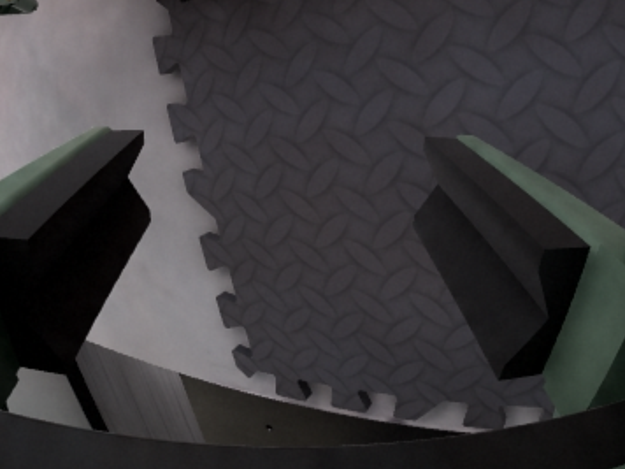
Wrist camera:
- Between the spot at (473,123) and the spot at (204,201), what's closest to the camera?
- The spot at (473,123)
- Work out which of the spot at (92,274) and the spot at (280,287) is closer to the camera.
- The spot at (92,274)
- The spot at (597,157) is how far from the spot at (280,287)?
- About 19.6 centimetres
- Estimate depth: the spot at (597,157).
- About 16.7 centimetres
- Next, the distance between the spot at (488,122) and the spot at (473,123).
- About 0.7 centimetres
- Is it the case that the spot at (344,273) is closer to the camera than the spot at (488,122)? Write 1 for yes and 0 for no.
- 0
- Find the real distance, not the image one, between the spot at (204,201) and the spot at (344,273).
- About 10.5 centimetres
